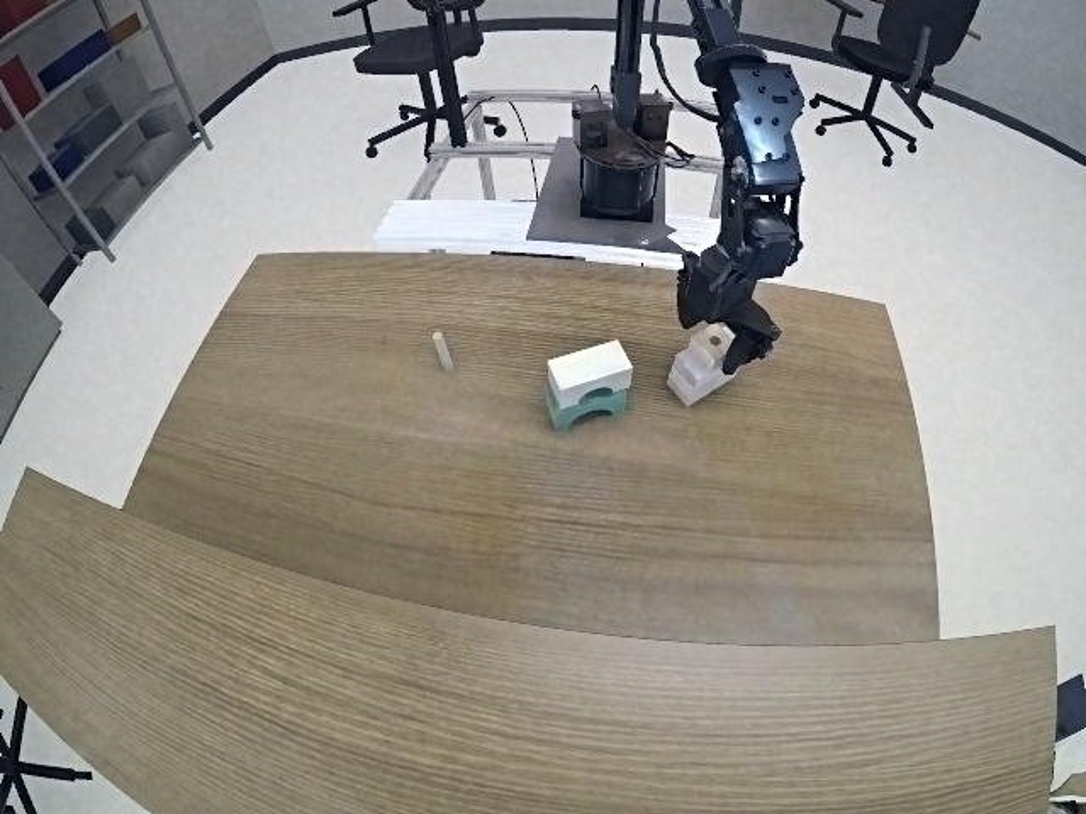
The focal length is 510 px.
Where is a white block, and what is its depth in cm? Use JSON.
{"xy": [691, 367], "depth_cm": 40.2}
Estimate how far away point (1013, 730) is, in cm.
15.5
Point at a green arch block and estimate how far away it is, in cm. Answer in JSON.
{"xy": [599, 395], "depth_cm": 41.1}
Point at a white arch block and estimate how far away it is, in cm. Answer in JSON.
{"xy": [586, 377], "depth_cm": 38.7}
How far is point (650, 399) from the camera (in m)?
0.44
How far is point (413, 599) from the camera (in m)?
0.36
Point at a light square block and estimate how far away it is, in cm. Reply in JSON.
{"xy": [715, 338], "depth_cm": 40.0}
